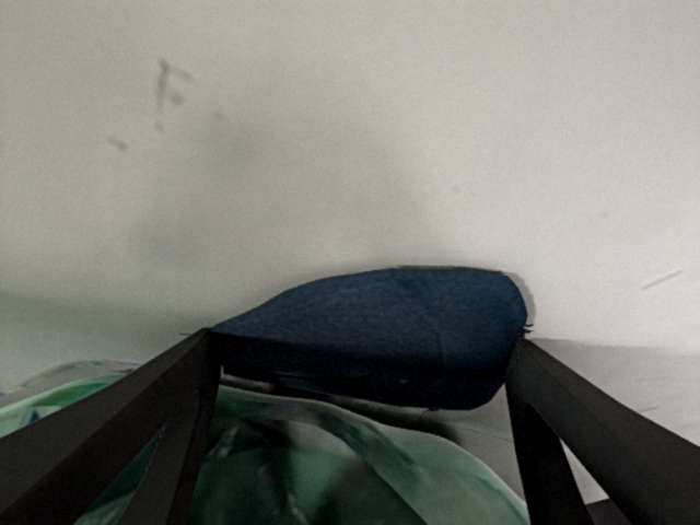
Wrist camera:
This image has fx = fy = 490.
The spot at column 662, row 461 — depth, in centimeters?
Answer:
Approx. 6.4cm
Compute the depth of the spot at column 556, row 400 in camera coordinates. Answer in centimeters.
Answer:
Approx. 8.8cm
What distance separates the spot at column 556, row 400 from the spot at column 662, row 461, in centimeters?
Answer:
Approx. 2.5cm
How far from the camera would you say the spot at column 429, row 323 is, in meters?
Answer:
Approx. 0.103m
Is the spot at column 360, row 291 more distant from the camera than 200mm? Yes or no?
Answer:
No
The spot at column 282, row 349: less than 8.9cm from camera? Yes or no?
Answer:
No
